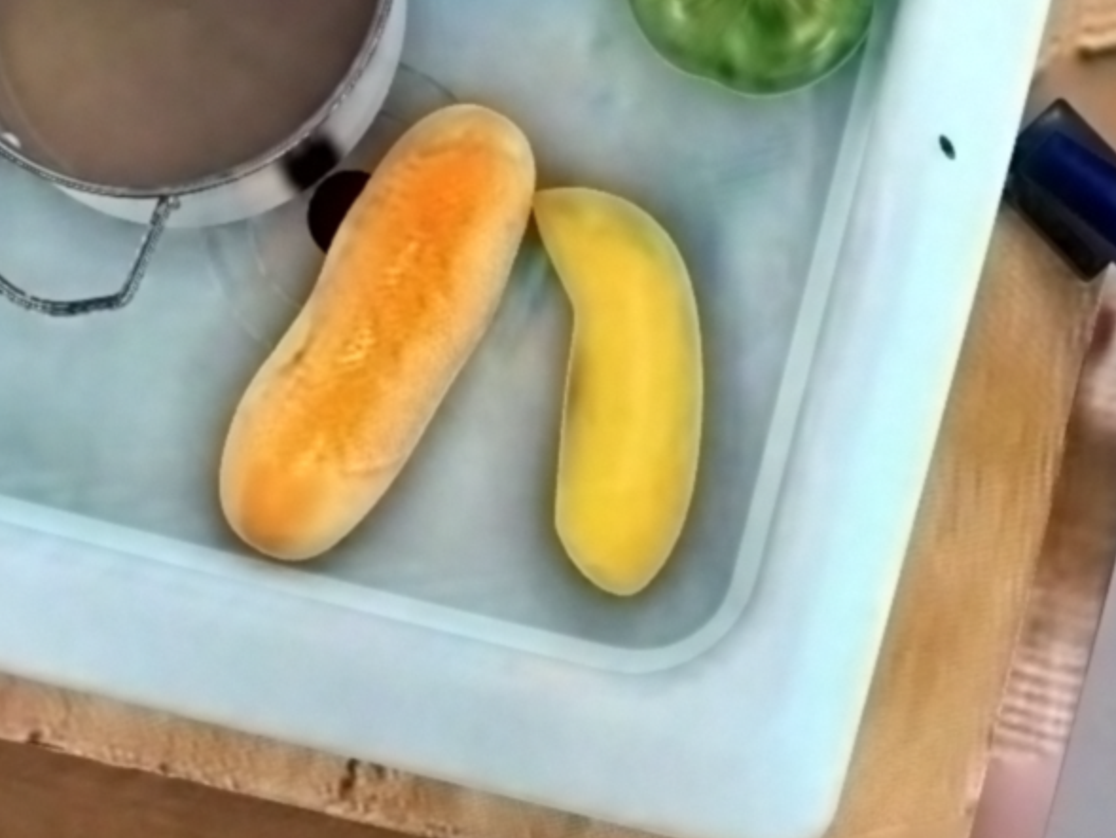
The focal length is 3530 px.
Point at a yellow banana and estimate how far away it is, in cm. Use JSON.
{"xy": [654, 336], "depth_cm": 68.5}
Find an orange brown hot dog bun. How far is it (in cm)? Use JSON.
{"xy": [387, 317], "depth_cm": 69.3}
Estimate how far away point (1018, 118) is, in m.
0.649
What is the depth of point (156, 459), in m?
0.720
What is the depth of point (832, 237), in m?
0.672
